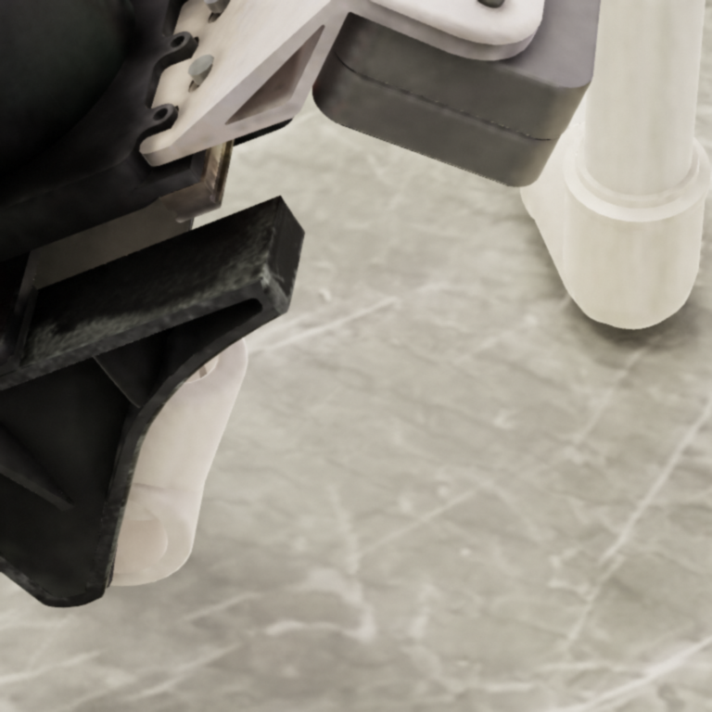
(1) Which one is closer to the lens, point (636, 637) or point (24, 44), in this image?
Solution: point (24, 44)
(2) Is point (470, 472) nearer the camera than point (190, 173), or is it the reverse?
Solution: point (190, 173)
(3) Which is nearer to the camera, would you say: point (496, 104) or point (332, 285)?
Solution: point (496, 104)
(4) Give an estimate of the distance between point (470, 472) and point (332, 285). (Unit: centimetres) Round it. Leave out the unit.
Solution: 7
(5) From the camera, how far is point (34, 425), in centimetres? Round it. Leave out the unit.
Solution: 52
(6) Find the real distance, not the image one, between point (190, 173) and point (636, 637). (Unit: centimetres) Round it. Leave out the unit.
Solution: 21
